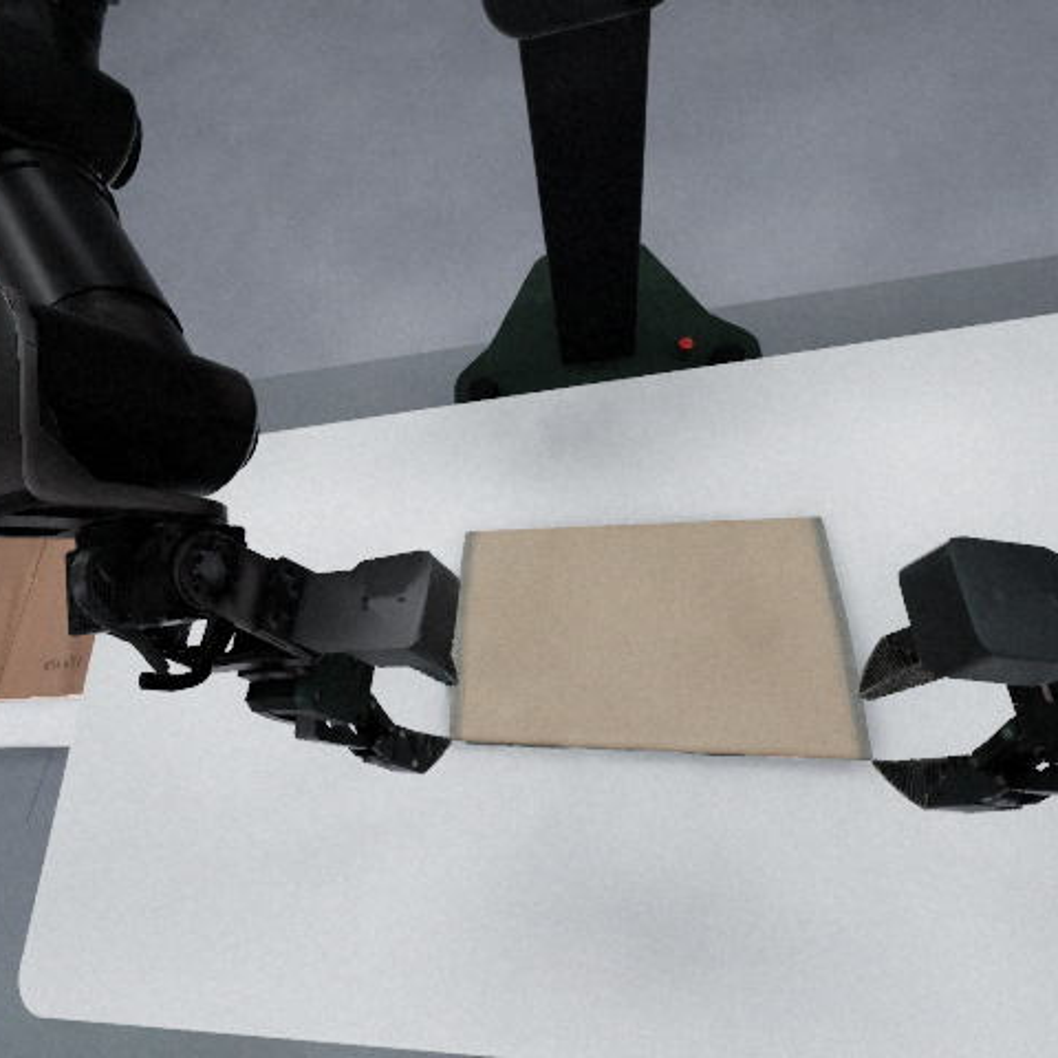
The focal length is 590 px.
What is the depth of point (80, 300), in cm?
28.6
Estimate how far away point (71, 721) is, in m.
1.446
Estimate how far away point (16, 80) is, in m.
0.342
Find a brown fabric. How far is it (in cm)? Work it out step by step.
Position in the image: (668, 655)
Edge pixels: (661, 522), (661, 751)
Apparent span = 751 - 522 = 229 px
Real span ~ 20.7 cm
Depth = focal length * real span / apparent span = 590 * 20.7 / 229 = 53.3 cm
